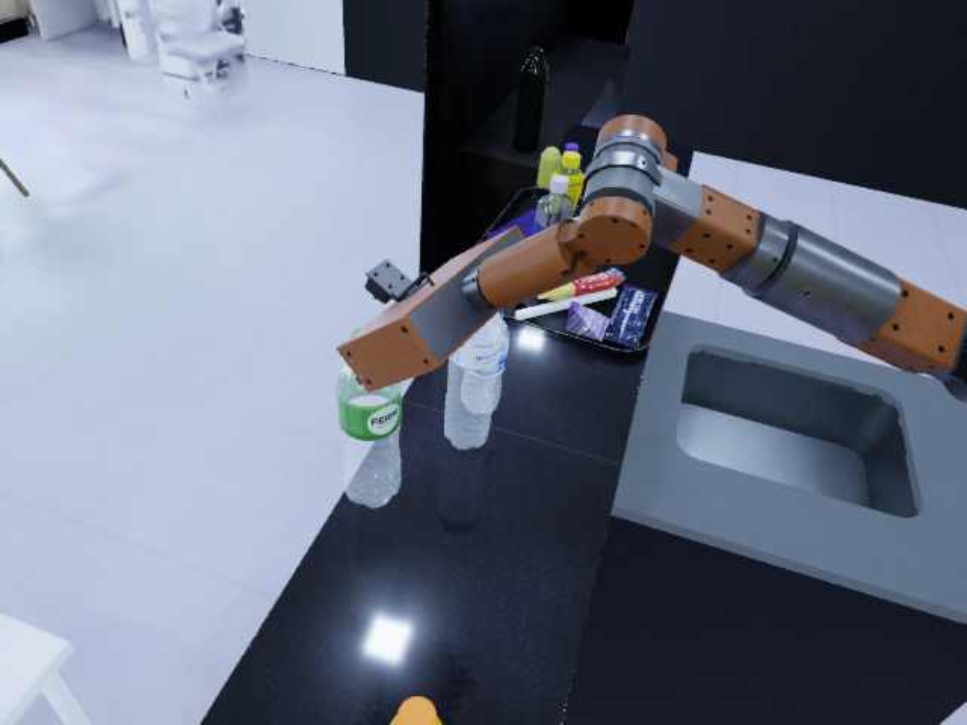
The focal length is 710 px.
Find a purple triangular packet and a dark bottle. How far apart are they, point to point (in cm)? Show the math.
Purple triangular packet: at (579, 319), depth ≈ 111.2 cm
Dark bottle: at (534, 67), depth ≈ 154.0 cm
Difference across the image ≈ 57.8 cm
Depth difference = 154.0 - 111.2 = 42.8 cm
Distance = √(difference across the image² + depth difference²) = √(57.8² + 42.8²) = 71.9 cm
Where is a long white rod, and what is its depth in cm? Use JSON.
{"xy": [535, 307], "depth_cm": 113.9}
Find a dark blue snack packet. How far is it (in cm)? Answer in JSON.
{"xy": [641, 299], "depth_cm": 119.4}
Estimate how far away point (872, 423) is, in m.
1.576
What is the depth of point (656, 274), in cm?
130.0
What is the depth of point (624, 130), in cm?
45.9
